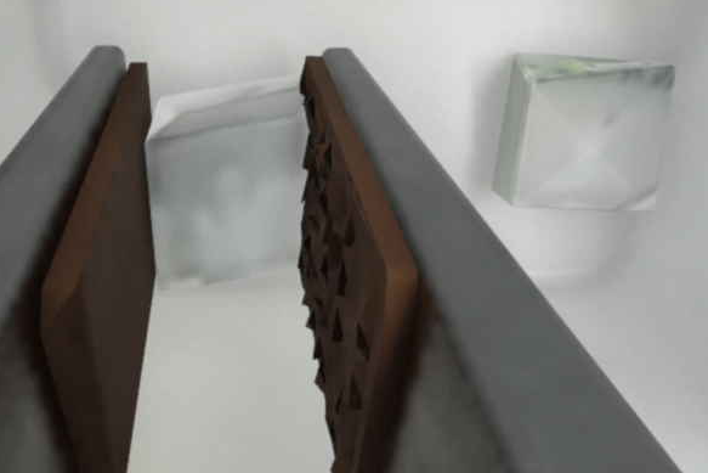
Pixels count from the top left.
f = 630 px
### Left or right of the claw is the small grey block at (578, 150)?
Right

